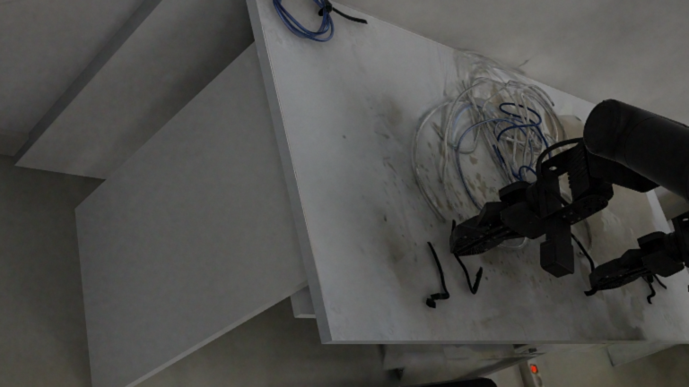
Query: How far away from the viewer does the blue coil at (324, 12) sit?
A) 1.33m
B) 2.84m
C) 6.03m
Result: A
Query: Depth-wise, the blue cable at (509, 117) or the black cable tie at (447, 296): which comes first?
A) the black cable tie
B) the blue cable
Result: A
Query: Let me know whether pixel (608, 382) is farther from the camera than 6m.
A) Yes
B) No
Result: B
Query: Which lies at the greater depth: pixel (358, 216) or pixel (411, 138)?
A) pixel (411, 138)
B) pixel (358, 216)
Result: A
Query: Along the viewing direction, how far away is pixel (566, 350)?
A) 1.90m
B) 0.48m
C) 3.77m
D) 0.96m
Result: A
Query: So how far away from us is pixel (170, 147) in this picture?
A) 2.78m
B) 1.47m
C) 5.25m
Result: B
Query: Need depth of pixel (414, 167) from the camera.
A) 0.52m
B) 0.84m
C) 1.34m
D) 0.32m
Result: C
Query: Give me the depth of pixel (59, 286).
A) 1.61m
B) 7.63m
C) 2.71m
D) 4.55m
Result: A
